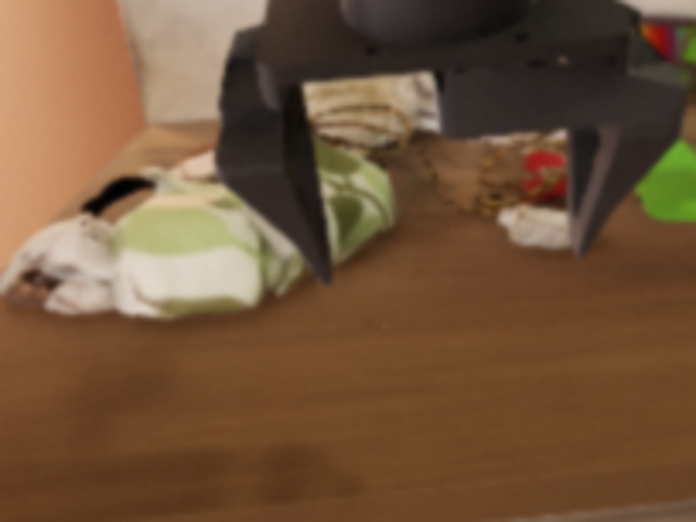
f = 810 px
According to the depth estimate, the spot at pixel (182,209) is 62 centimetres from the camera.
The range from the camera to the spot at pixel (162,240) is 60 centimetres.
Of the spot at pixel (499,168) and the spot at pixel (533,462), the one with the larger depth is the spot at pixel (499,168).
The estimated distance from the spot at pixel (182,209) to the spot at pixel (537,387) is 30 centimetres.
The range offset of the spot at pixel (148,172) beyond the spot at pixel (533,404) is 25 centimetres.
